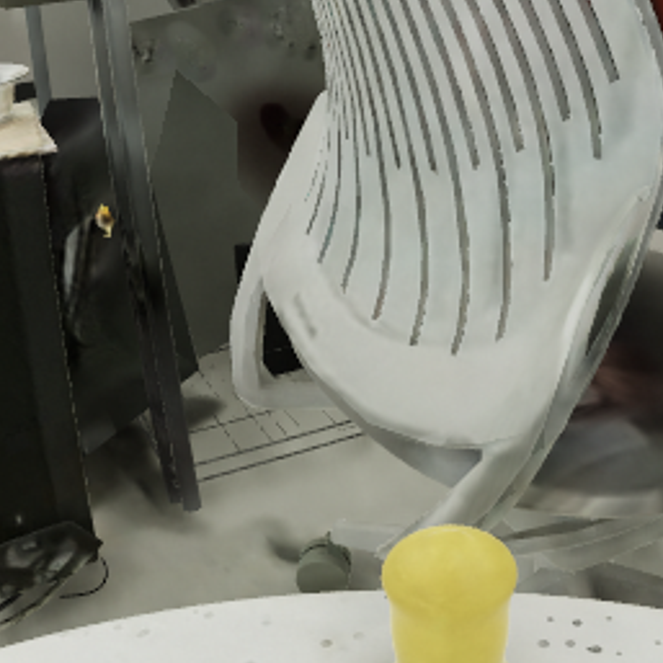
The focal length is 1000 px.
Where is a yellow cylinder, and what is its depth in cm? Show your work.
Position in the image: (447, 651)
Edge pixels: (389, 626), (507, 626)
Apparent size = 507 - 389 = 118 px
Real size ≈ 2.9 cm
Depth = focal length × real size / apparent size = 1000 × 2.9 / 118 = 24.6 cm
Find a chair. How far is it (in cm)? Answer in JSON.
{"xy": [504, 24], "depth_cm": 51.0}
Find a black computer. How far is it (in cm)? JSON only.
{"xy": [14, 421], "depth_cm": 112.5}
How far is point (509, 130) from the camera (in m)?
0.54
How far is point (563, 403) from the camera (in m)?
0.51
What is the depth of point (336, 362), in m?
0.68
